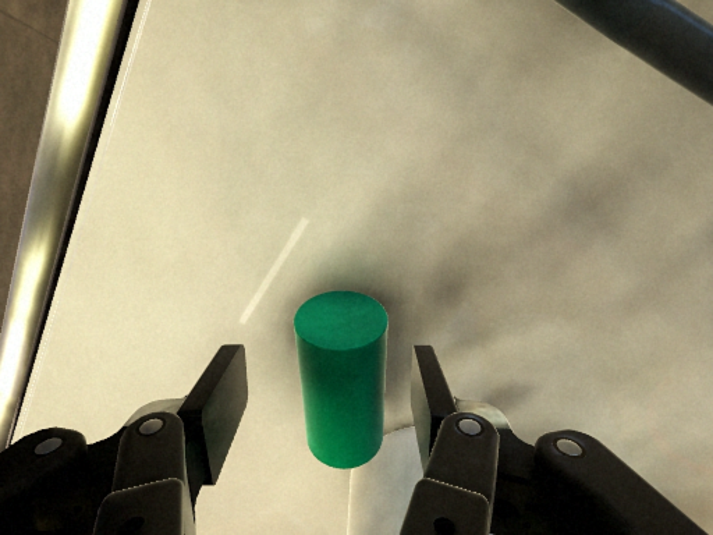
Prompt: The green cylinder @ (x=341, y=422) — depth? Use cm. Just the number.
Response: 13.8

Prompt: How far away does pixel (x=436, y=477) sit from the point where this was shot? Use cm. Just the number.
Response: 7.5

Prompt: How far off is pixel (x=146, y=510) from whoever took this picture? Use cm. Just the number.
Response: 6.3

